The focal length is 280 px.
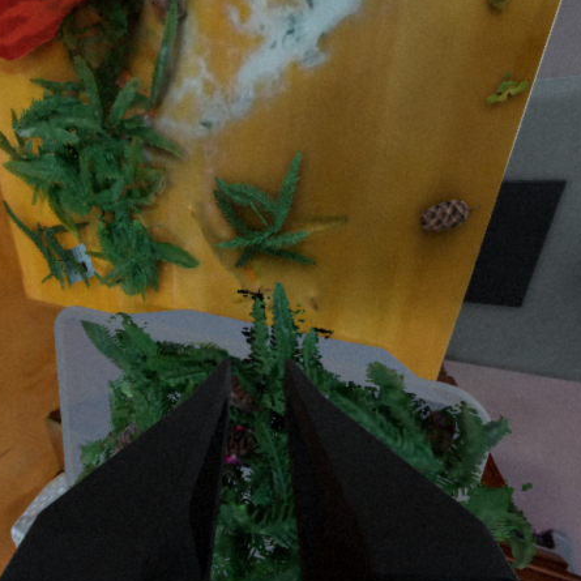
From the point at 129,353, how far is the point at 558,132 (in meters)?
0.630

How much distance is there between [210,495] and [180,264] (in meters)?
0.279

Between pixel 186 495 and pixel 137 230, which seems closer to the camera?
pixel 186 495

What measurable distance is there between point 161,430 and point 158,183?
0.305 meters

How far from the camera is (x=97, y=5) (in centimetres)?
23.1

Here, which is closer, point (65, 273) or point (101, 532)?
point (101, 532)

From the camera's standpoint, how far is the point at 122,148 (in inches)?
10.94

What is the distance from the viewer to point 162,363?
0.541 feet

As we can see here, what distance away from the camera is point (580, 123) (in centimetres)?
47.3

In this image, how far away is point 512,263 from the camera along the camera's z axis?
1.724ft

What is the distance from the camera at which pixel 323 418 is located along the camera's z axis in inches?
2.64

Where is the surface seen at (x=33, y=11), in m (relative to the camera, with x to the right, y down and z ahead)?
(-0.236, -0.249, 0.229)

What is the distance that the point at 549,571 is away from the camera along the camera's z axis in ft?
1.044

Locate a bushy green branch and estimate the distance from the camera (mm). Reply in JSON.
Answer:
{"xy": [137, 235], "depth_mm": 296}

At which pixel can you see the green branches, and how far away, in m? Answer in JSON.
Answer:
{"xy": [438, 439], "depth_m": 0.134}

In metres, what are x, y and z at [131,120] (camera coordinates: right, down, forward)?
(-0.165, -0.167, 0.264)

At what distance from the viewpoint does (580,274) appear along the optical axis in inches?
20.43

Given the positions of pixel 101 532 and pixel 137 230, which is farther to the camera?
pixel 137 230

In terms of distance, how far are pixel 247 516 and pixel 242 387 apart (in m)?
0.061
